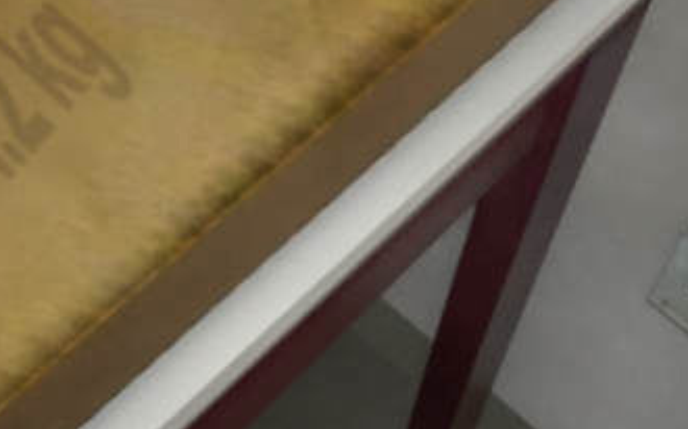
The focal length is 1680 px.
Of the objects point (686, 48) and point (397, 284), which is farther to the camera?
point (397, 284)

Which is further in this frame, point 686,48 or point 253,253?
point 686,48

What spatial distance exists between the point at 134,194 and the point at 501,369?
30.26 inches

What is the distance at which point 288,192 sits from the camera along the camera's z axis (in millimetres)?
705

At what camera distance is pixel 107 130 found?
26.69 inches

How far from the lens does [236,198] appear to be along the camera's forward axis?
0.67m

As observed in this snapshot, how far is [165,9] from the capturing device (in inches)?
27.92

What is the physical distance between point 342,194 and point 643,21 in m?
0.28

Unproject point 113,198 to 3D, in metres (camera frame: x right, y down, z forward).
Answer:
(-0.090, -0.006, 0.663)

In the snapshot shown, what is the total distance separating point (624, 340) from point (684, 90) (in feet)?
0.95

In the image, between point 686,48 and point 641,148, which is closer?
point 686,48

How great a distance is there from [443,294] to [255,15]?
69.2 cm

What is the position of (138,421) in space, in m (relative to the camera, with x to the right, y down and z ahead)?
(-0.085, 0.086, 0.702)

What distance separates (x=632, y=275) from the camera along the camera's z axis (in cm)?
115.0

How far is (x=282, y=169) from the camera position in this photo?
0.68 metres

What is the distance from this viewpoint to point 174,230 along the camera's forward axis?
0.66 metres

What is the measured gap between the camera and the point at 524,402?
1401 mm
